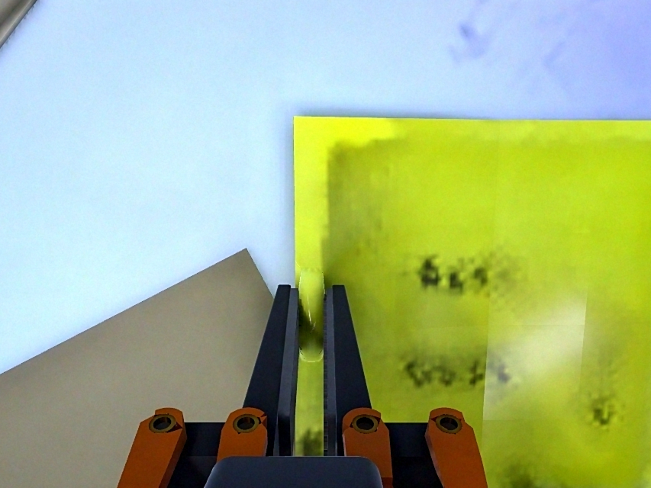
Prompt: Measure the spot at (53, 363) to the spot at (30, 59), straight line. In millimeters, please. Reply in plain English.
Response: The real-world distance between the spot at (53, 363) and the spot at (30, 59) is approximately 123 mm.

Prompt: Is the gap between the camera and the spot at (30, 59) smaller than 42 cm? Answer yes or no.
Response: Yes

